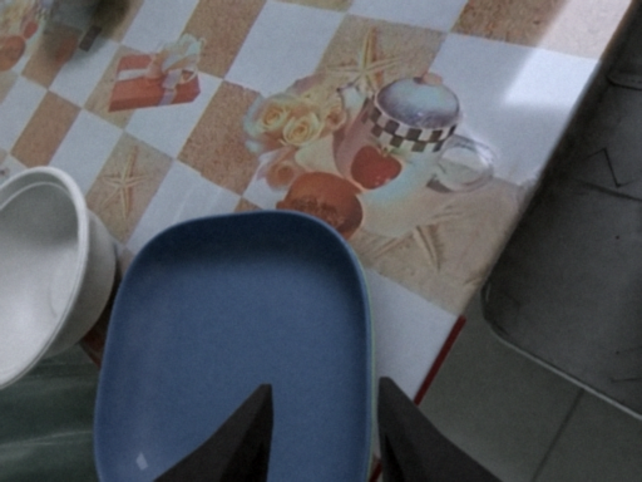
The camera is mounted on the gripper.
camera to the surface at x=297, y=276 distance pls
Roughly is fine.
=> 19 cm
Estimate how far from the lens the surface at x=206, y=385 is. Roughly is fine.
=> 19 cm
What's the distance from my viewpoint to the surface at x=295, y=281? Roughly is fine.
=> 19 cm
